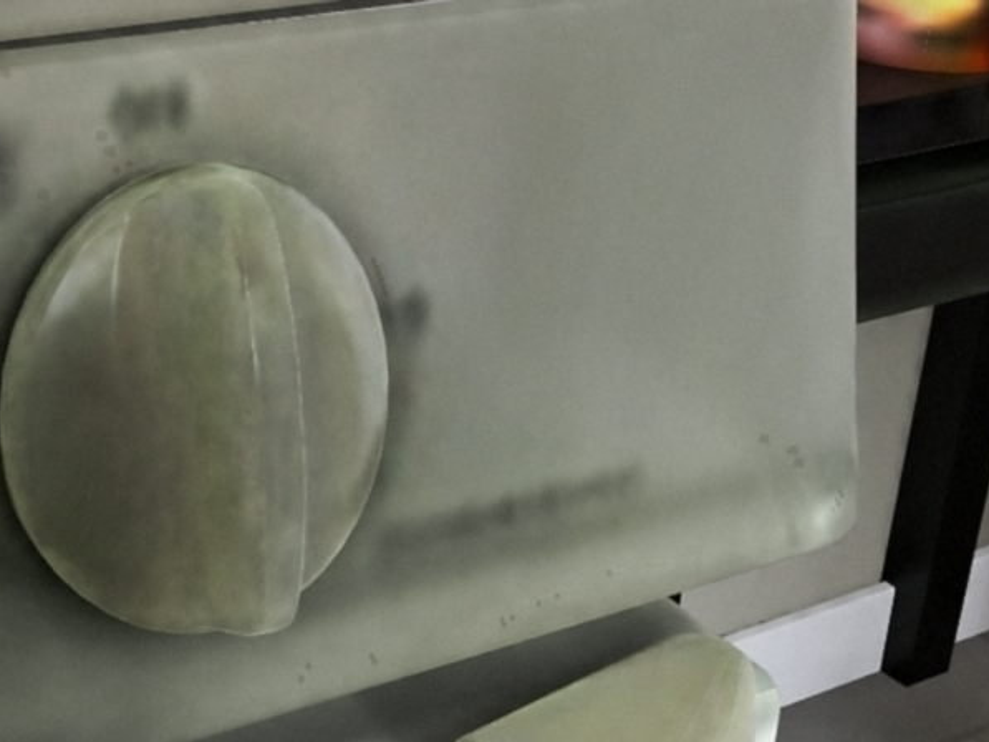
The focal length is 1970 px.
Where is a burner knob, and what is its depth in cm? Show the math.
Pixel: (149, 413)
Edge pixels: (183, 632), (203, 162)
Apparent size = sqrt((203 - 183)^2 + (632 - 162)^2) = 470 px
True size ≈ 5.7 cm
Distance = focal length * true size / apparent size = 1970 * 5.7 / 470 = 23.9 cm
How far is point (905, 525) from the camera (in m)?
1.650
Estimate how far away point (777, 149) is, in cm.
28.5
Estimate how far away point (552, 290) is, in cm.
27.0
